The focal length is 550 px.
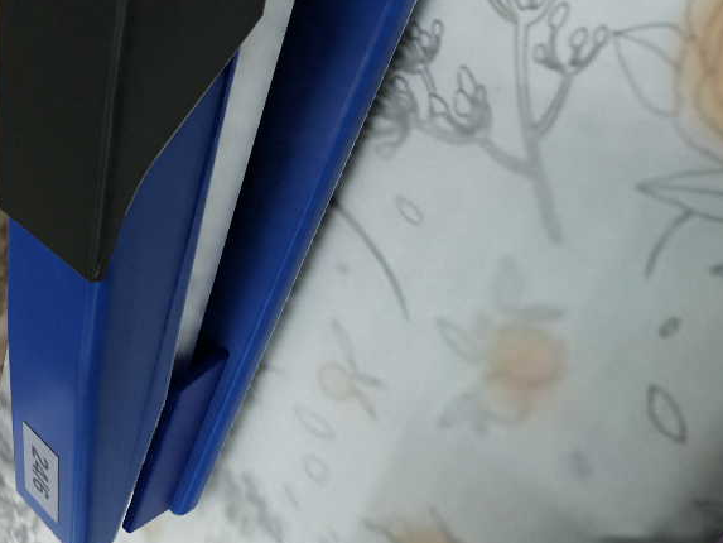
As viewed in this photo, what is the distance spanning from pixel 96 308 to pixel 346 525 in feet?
0.252

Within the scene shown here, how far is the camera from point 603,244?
0.094 metres

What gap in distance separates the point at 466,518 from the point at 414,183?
6.8cm

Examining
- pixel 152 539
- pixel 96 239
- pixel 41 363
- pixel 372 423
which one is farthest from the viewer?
pixel 152 539

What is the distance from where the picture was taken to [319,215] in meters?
0.113

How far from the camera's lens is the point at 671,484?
93 mm

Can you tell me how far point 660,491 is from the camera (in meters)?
0.094

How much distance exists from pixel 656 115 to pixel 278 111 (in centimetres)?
6.8

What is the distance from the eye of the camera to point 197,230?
93mm

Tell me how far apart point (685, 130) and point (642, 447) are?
5.3 cm

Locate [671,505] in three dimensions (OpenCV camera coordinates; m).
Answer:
(0.053, 0.040, 0.093)

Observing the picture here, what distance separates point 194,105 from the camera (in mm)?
78

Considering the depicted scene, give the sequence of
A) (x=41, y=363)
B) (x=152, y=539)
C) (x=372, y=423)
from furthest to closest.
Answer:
1. (x=152, y=539)
2. (x=372, y=423)
3. (x=41, y=363)

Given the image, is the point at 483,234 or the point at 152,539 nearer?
the point at 483,234

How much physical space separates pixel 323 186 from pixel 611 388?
0.064m

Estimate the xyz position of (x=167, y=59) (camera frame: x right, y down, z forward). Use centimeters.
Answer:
(-2.5, -2.7, 7.0)

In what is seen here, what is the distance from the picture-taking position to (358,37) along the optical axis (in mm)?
100

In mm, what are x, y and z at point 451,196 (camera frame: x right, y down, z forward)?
(17, -14, 105)

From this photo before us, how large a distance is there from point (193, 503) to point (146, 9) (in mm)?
118

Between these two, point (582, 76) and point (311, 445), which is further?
point (311, 445)

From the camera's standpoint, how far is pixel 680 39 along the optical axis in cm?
8.6

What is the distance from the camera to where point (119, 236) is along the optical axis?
0.260 ft
